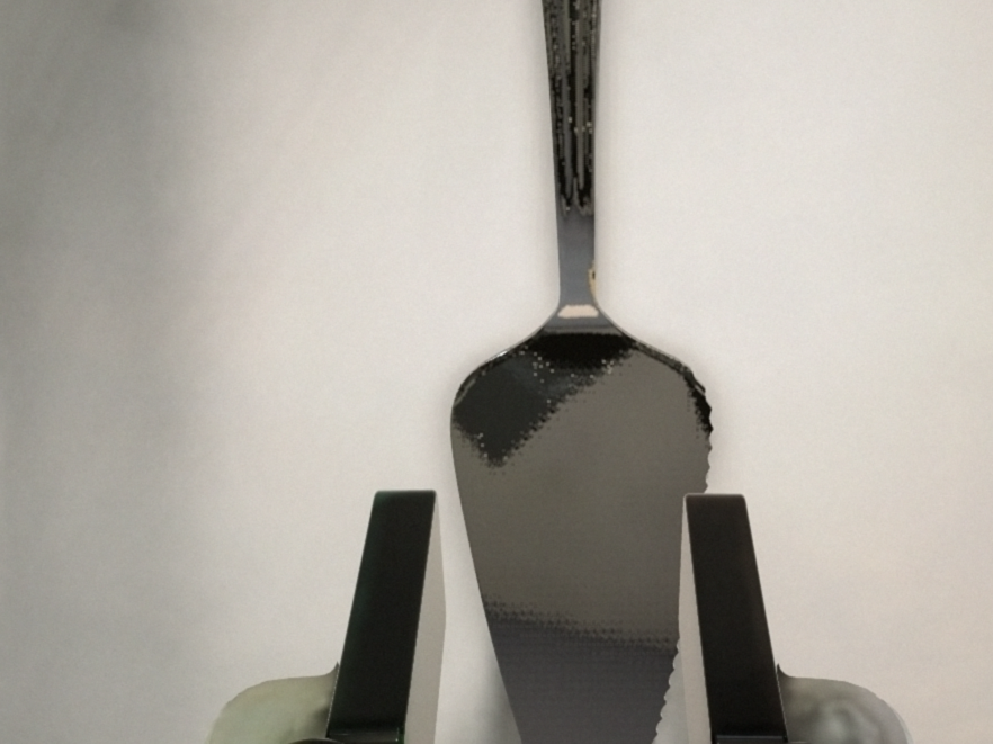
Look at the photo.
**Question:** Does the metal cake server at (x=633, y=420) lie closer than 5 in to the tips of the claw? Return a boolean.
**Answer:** True

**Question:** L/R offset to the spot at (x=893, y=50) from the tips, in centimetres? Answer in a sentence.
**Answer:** Measured sideways from the fingers, the position of the spot at (x=893, y=50) is 5.2 cm right.

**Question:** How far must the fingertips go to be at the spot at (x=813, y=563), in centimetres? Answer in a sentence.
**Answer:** The Euclidean distance from the gripper fingertips to the spot at (x=813, y=563) is 11.1 cm.

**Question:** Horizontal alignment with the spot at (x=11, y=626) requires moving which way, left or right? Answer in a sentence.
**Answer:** To center on the spot at (x=11, y=626), the arm must translate left.

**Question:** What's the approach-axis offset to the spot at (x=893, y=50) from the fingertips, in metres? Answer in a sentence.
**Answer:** Looking down the gripper's axis, the fingertips are behind the spot at (x=893, y=50) by 0.077 m.

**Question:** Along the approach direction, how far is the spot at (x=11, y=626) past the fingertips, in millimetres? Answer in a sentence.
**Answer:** Looking down the gripper's axis, the fingertips are behind the spot at (x=11, y=626) by 73 mm.

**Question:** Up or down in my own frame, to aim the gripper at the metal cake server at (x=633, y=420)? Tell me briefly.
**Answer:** Go down.

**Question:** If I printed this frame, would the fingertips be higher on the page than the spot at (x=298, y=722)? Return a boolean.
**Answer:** True.

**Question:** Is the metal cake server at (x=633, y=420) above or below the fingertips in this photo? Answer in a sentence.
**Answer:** The metal cake server at (x=633, y=420) appears above the fingertips in the photo.

